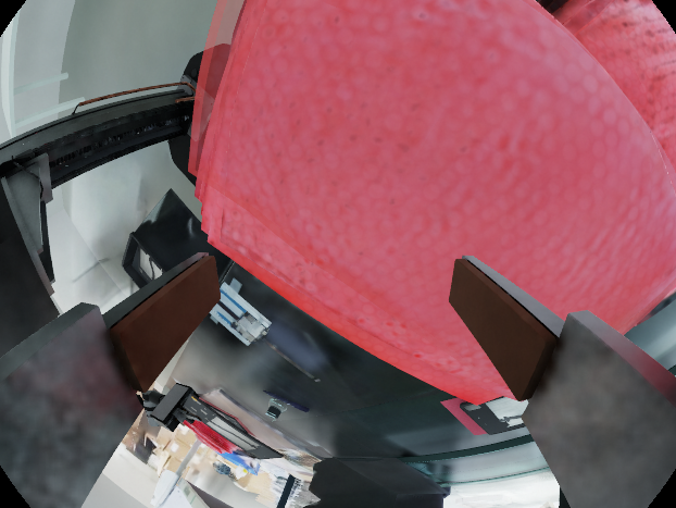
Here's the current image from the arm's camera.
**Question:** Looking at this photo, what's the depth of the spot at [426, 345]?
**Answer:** 175 millimetres

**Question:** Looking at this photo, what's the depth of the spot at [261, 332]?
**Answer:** 490 millimetres

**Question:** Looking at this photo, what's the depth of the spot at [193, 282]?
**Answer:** 67 millimetres

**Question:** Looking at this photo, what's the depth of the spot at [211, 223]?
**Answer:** 188 millimetres

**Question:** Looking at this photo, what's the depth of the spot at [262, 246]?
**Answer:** 179 millimetres

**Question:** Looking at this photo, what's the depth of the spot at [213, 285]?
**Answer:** 79 millimetres

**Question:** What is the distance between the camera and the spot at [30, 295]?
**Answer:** 258 millimetres

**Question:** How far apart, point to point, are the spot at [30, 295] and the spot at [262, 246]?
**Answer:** 491 millimetres

